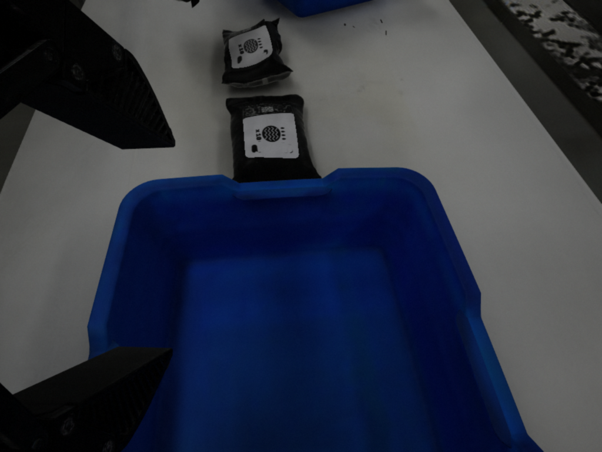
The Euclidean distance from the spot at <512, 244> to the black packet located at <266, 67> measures 34.0 centimetres.
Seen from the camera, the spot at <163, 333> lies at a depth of 29.4 centimetres.
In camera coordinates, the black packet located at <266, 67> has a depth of 47.4 centimetres.
